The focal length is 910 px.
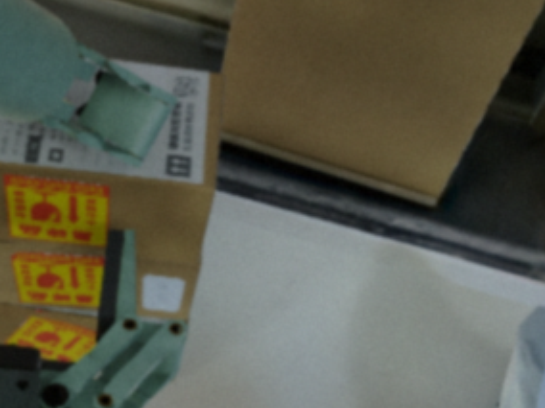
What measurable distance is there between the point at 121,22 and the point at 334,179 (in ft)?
0.694

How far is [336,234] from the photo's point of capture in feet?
2.192

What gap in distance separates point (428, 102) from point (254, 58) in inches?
4.58

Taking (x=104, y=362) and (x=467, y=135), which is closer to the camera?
(x=104, y=362)

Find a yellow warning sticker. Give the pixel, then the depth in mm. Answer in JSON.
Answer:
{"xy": [73, 209], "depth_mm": 436}

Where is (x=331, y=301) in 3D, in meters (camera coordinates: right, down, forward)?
(0.040, 0.068, 0.630)

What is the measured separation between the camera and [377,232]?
2.193ft

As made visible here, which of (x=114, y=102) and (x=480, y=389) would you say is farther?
(x=480, y=389)

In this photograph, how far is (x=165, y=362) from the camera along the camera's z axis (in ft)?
1.295

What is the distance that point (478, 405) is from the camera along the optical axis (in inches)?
23.71

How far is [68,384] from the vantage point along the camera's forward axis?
0.358 metres

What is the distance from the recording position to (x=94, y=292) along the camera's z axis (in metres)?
0.496

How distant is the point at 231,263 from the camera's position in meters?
0.634

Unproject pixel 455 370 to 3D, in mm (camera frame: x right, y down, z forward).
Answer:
(123, 112, 615)

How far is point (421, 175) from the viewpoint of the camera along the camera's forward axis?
64.3cm

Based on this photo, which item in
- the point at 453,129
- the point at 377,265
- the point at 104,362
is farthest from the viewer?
the point at 377,265

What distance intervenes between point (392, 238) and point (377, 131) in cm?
9.0
